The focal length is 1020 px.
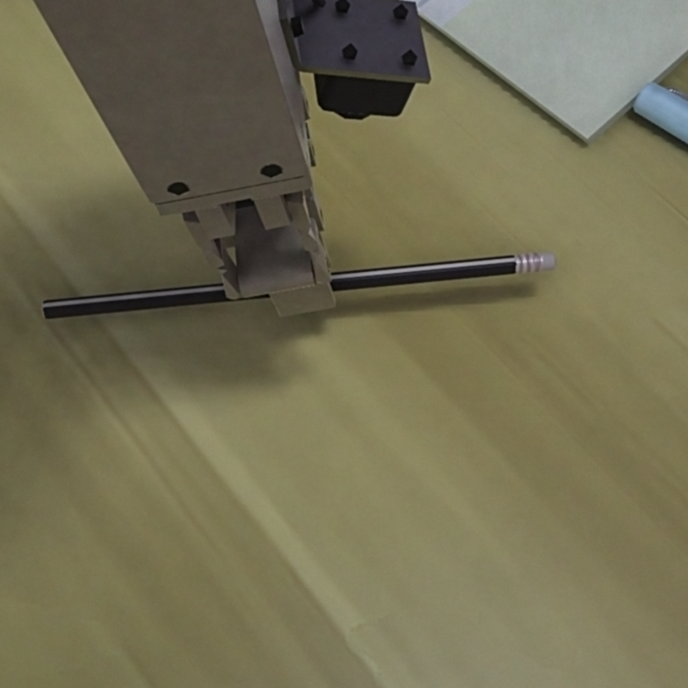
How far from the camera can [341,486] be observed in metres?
0.365

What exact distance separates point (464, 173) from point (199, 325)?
129 millimetres

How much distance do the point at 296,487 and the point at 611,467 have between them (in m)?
0.113

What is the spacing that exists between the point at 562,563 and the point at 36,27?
1.060ft

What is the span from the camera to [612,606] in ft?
1.138

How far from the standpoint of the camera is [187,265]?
1.334 ft

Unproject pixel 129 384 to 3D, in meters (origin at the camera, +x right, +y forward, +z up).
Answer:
(-0.081, 0.383, -0.015)

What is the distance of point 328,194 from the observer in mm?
422

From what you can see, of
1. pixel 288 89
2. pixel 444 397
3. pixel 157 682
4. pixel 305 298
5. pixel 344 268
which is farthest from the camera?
pixel 344 268

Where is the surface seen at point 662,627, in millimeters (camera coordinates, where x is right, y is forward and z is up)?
(106, 344, -94)

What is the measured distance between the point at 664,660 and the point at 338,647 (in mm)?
107

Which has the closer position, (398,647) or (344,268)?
(398,647)

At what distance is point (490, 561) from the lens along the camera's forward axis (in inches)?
13.92

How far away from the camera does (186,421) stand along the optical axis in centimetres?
37.6

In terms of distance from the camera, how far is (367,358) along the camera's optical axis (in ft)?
1.274

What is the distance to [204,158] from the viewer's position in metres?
0.235

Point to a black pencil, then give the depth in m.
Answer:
(350, 279), 0.370 m

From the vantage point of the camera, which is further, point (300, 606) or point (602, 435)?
point (602, 435)
